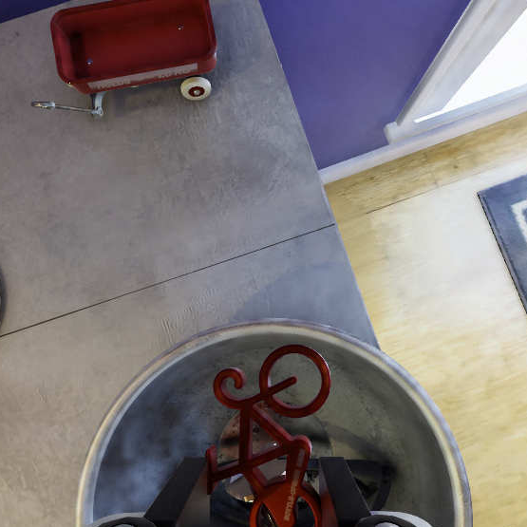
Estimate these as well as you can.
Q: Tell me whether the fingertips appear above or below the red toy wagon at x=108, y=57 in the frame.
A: The fingertips appear below the red toy wagon at x=108, y=57 in the frame.
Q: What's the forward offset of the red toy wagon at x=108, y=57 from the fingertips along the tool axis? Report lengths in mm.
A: That'd be 126 millimetres.
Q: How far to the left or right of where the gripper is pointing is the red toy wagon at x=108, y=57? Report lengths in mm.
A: Roughly 108 millimetres left for the red toy wagon at x=108, y=57.
